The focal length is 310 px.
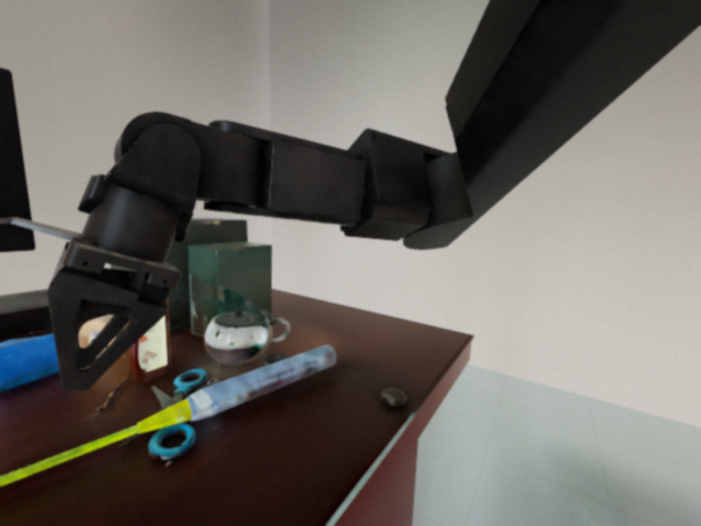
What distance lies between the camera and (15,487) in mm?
230

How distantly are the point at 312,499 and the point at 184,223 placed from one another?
236 mm

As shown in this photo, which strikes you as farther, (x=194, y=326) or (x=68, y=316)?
(x=194, y=326)

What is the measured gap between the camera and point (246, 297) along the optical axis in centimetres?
51.5

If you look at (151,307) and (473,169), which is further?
(473,169)

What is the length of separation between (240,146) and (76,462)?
0.296m

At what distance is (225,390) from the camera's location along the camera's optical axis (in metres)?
0.310

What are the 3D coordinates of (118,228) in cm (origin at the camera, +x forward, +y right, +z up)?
(21.7, -16.4, 2.4)

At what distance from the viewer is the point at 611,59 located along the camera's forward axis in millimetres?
155

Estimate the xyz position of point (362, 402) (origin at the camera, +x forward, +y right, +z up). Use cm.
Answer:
(34.5, 1.3, -15.7)

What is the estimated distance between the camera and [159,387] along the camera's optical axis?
364 millimetres

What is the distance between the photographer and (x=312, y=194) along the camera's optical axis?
299 mm

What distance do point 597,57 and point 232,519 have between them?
1.149 feet

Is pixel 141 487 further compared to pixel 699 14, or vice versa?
pixel 141 487

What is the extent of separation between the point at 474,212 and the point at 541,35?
19.1 centimetres

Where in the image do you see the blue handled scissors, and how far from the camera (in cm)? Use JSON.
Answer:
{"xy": [157, 452], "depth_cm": 25.6}

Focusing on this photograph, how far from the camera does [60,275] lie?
189 millimetres

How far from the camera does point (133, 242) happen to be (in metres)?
0.222
